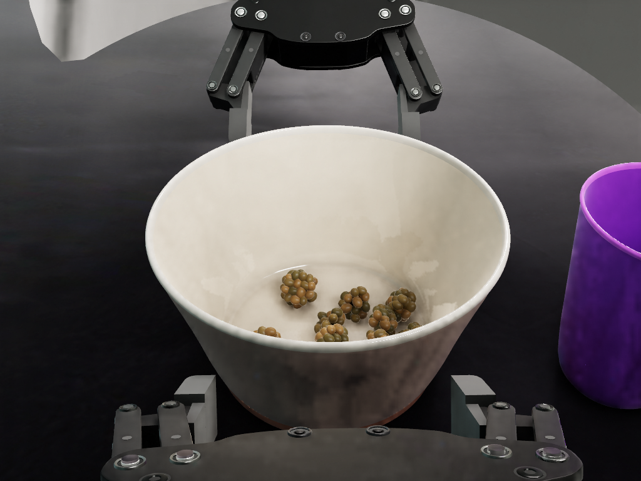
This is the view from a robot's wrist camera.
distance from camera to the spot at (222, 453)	13 cm
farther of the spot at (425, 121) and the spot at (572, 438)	The spot at (425, 121)
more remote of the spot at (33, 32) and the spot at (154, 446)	The spot at (33, 32)
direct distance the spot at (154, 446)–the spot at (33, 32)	52 cm
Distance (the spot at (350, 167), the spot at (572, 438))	14 cm
